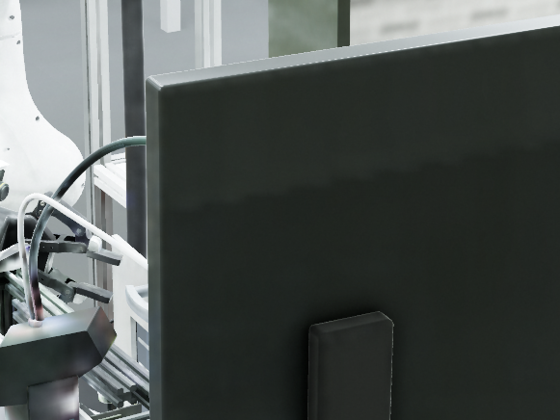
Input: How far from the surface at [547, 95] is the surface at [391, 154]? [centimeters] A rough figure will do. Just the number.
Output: 13
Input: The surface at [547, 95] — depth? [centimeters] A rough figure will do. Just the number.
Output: 165
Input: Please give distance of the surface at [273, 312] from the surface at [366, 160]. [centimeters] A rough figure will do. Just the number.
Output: 13
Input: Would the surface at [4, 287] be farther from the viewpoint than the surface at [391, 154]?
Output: yep
